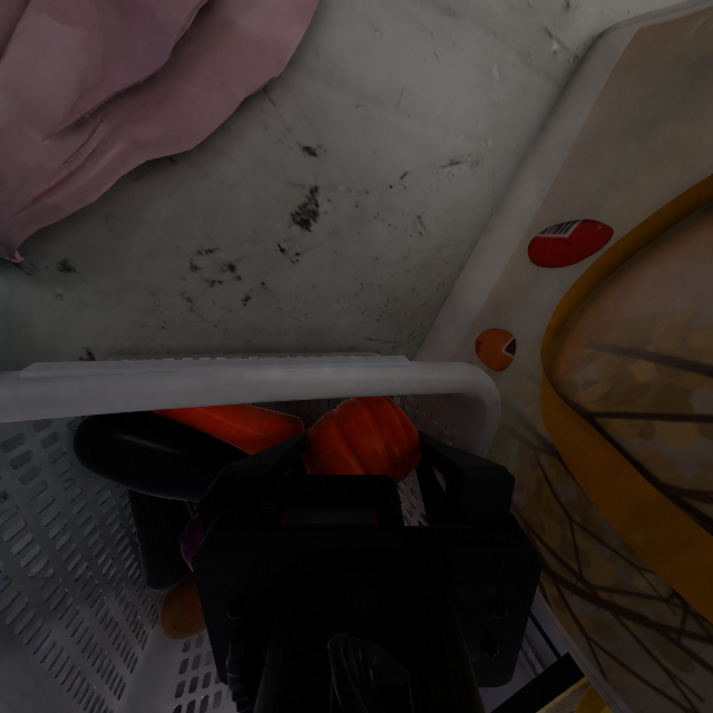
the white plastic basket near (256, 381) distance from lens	9.7 cm.
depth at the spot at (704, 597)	7.9 cm.
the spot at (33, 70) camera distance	9.6 cm.
